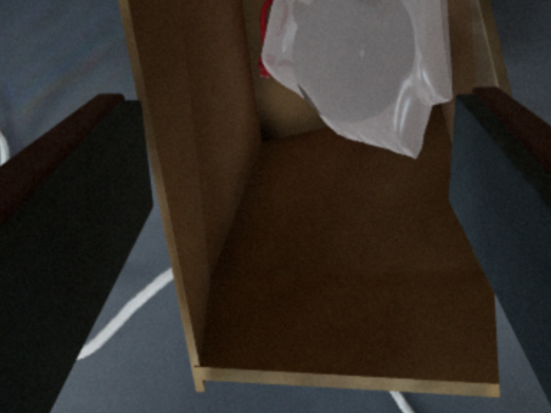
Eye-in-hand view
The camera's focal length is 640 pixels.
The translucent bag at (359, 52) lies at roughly 22.5 centimetres from the camera.
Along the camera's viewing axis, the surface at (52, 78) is 30.7 centimetres out.
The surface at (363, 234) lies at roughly 20.1 centimetres from the camera.
